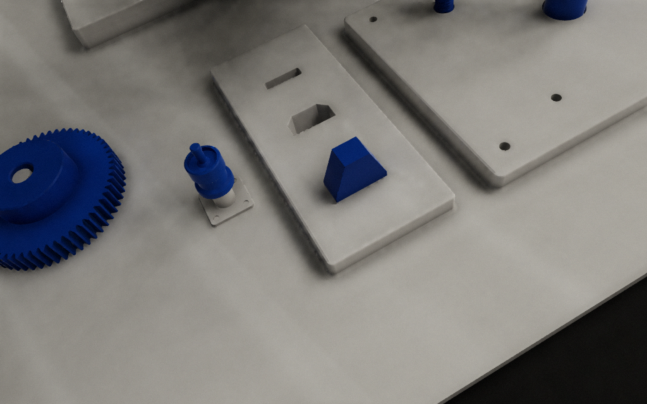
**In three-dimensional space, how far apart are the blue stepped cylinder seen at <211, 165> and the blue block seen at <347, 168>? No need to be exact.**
5cm

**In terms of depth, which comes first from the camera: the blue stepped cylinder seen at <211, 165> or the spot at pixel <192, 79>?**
The blue stepped cylinder seen at <211, 165>

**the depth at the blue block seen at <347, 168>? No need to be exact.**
16cm

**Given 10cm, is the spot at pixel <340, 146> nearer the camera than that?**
No

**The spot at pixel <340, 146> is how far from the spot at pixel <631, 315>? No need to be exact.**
10cm

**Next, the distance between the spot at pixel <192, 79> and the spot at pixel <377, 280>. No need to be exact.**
14cm

